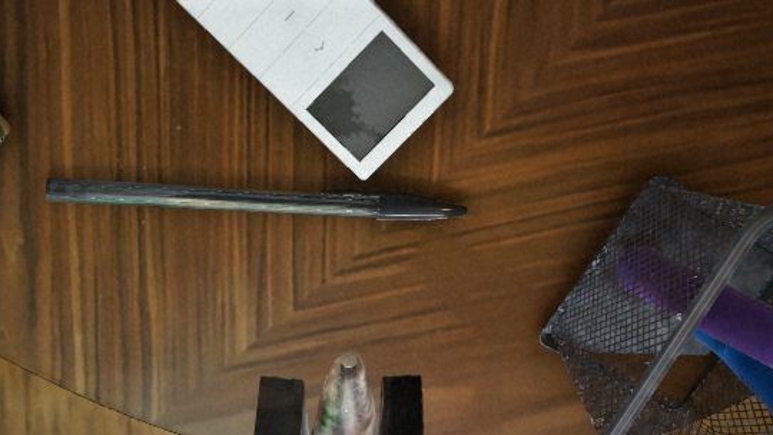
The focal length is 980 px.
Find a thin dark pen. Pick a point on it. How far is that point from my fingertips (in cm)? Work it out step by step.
Where the fingertips would meet: at (343, 426), depth ≈ 15.6 cm
Thin dark pen: at (322, 205), depth ≈ 34.4 cm
Forward = object depth - fingertip depth = 34.4 - 15.6 = 18.8 cm
Right of the fingertips ≈ -0.7 cm
Down from the fingertips ≈ -5.1 cm
Distance = sqrt(forward^2 + right^2 + down^2) = sqrt(18.8^2 + (-0.7)^2 + (-5.1)^2) = 19.5 cm
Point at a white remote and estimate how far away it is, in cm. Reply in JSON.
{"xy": [322, 55], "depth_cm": 32.0}
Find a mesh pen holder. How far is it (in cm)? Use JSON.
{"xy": [740, 243], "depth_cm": 26.2}
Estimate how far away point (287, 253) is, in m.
0.357
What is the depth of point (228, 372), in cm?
36.9
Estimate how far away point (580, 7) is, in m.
0.340
